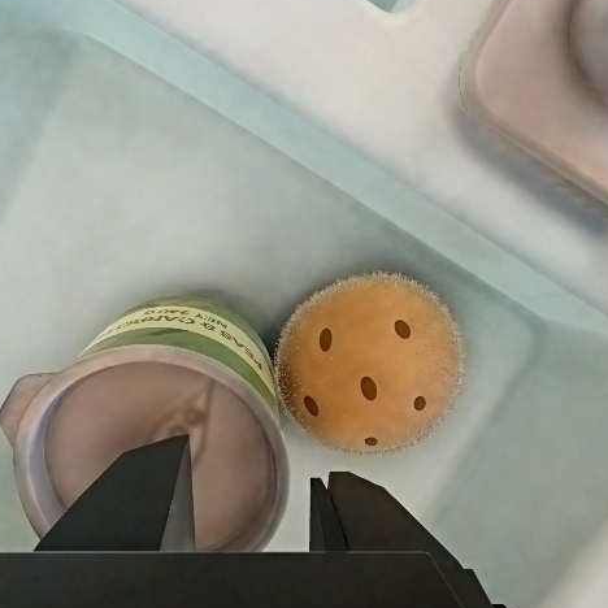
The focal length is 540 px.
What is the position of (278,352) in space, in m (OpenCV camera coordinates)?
(-0.008, 0.015, 0.171)

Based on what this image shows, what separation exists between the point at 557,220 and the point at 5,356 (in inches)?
6.70

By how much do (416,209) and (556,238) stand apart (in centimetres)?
3.2

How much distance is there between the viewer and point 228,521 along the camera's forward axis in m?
0.138

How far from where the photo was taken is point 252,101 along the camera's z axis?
0.126 m

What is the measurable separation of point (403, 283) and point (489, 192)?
48 mm

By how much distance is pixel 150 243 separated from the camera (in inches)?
6.86

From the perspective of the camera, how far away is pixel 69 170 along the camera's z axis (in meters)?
0.167

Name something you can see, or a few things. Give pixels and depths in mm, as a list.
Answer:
- orange-brown cookie [377,339]: 154 mm

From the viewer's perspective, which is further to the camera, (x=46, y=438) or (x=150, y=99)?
(x=150, y=99)

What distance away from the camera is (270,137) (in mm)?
154

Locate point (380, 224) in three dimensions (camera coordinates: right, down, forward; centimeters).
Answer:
(2.4, -2.6, 17.7)

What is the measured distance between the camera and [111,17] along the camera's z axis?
123mm

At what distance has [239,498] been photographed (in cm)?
13.7

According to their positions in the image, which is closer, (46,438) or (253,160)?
(46,438)

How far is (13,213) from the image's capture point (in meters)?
0.169

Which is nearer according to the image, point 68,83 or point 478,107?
point 478,107

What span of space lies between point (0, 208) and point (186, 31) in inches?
3.82
